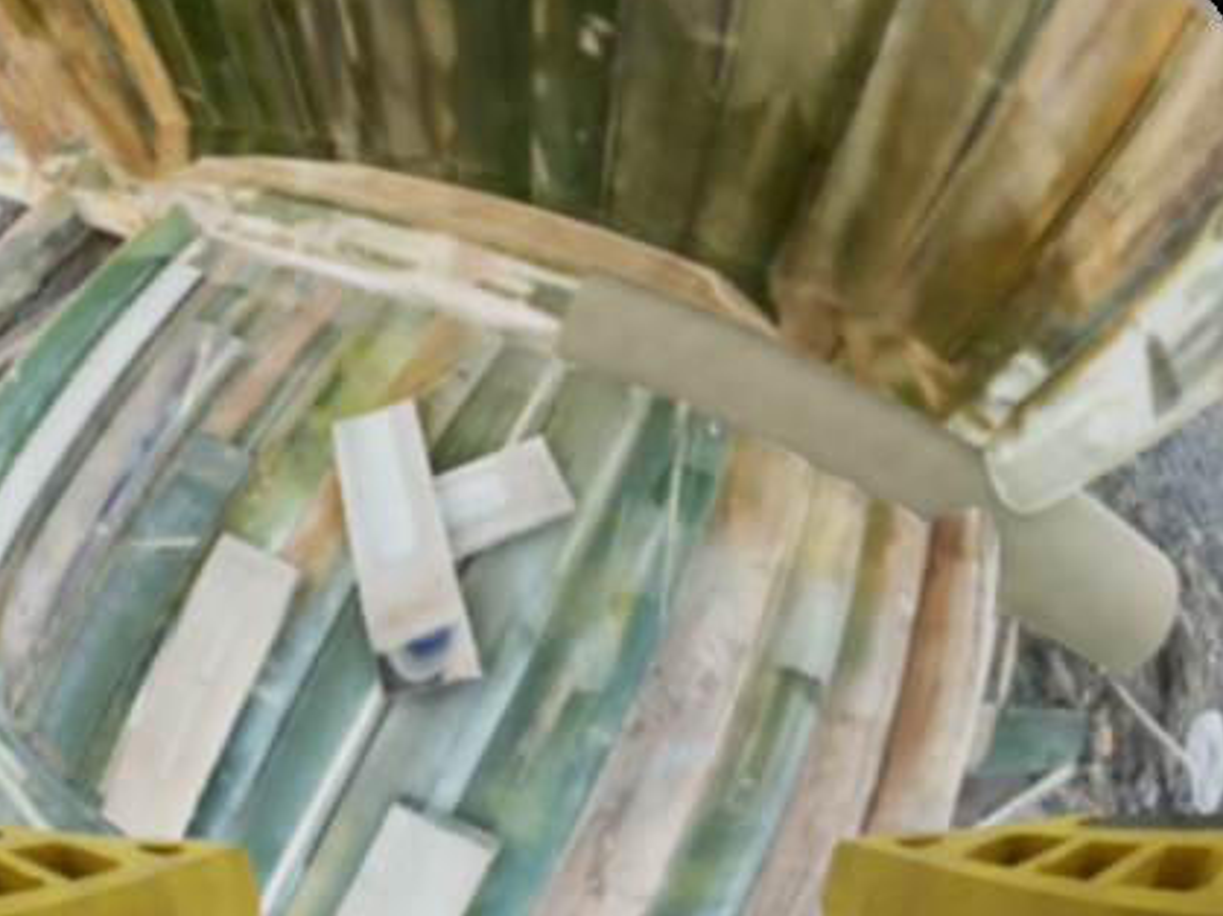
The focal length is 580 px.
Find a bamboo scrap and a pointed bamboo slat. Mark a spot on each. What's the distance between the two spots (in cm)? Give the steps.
Bamboo scrap: pixel (389, 570), depth ≈ 27.2 cm
Pointed bamboo slat: pixel (103, 509), depth ≈ 28.3 cm
Gap in the image plane ≈ 18.8 cm
Depth gap = 28.3 − 27.2 = 1.1 cm
Total distance = √(gap in the image plane² + depth gap²) = √(18.8² + 1.1²) = 18.8 cm
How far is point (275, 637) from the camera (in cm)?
26.9
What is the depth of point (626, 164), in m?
0.264
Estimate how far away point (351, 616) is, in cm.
28.1
